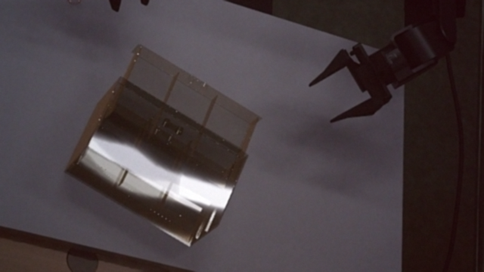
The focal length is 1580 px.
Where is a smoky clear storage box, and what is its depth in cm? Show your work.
Position in the image: (161, 109)
Edges: (96, 104), (235, 186)
Apparent size = √((235 − 96)² + (186 − 104)²) = 161 px
True size ≈ 24.6 cm
Distance from the camera = focal length × true size ÷ apparent size = 1580 × 24.6 ÷ 161 = 241.4 cm
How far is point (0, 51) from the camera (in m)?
2.445
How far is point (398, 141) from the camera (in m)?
2.746
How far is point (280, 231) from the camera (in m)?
2.561
